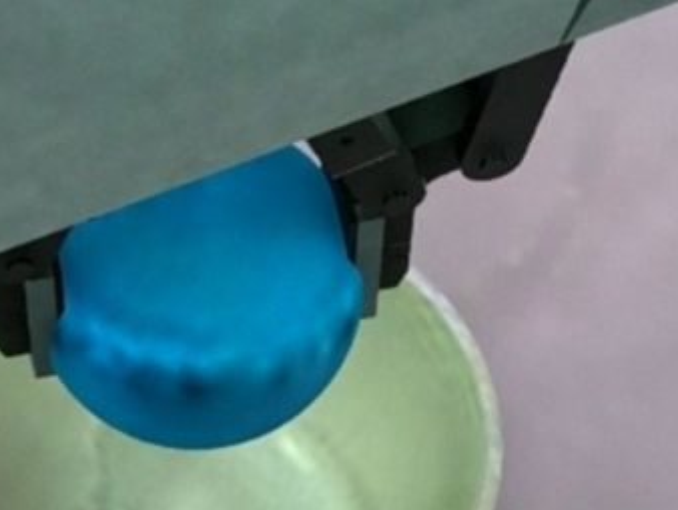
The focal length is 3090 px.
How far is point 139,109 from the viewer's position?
0.970 feet

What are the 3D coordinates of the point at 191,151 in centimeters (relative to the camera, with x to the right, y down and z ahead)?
(-1.5, -1.0, 30.8)

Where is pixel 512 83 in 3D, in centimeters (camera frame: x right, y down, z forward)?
(3.0, -3.0, 54.5)

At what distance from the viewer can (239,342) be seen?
1.855 ft

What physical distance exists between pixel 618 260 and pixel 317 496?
102 mm

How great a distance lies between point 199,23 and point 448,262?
45.3cm

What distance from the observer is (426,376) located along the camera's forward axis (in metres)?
0.683

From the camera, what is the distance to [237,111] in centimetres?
30.4

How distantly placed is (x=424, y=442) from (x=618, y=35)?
0.144m

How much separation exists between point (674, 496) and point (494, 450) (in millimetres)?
75

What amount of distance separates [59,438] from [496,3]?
39.3 centimetres

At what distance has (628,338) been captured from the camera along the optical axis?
0.732m

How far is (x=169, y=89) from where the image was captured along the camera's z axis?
0.295 metres

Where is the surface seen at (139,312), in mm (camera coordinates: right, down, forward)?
(-36, 10, 564)

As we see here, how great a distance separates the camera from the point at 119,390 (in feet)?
1.879

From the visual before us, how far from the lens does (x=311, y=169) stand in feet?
1.919

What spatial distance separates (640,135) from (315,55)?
1.532 feet

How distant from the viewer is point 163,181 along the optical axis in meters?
0.313
